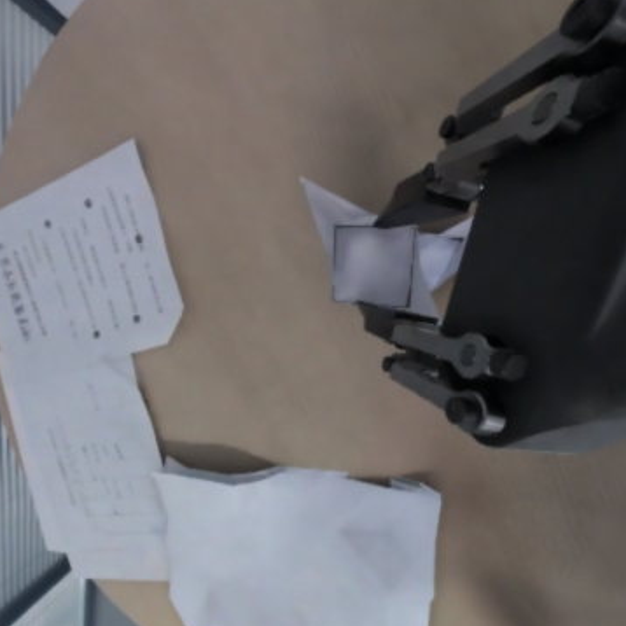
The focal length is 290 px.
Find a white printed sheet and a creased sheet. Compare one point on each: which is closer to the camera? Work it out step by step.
White printed sheet: at (109, 486), depth ≈ 36.9 cm
Creased sheet: at (289, 579), depth ≈ 32.1 cm
Comparison: 32.1 < 36.9
Answer: creased sheet
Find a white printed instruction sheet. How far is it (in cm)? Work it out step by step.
Position in the image: (83, 292)
Edge pixels: (50, 183), (99, 361)
Apparent size = √((99 - 50)² + (361 - 183)²) = 185 px
True size ≈ 20.5 cm
Distance from the camera = focal length × true size / apparent size = 290 × 20.5 / 185 = 32.1 cm
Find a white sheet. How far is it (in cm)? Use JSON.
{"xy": [35, 486], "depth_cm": 40.7}
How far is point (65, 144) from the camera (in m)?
0.313
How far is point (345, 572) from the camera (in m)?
0.285
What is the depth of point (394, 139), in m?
0.233
